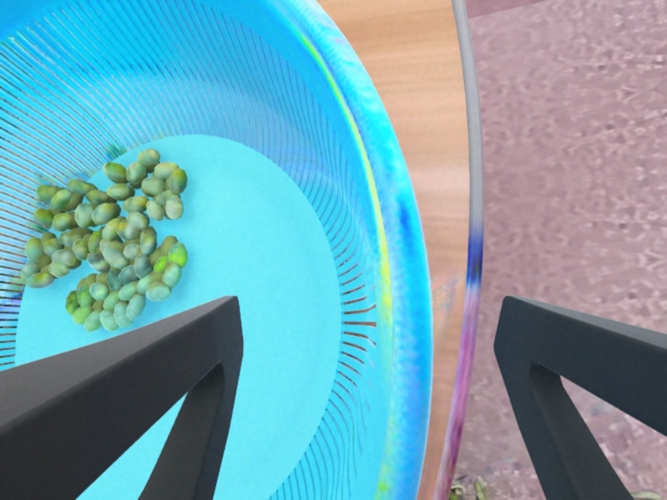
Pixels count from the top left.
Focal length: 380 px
In this image, the depth of the green shelled beans at (x=137, y=255) is roughly 208 mm.
When pixel (x=320, y=432) and pixel (x=152, y=110) are compared by distance to the camera, the closer is pixel (x=320, y=432).
The depth of pixel (x=234, y=215) is 202 mm.
The depth of pixel (x=312, y=426) exceeds that of pixel (x=378, y=99) by 73 mm.
The distance from the camera to pixel (x=278, y=299) is 185 mm.
Along the camera's viewing axis, pixel (x=295, y=159) is 172 mm out.
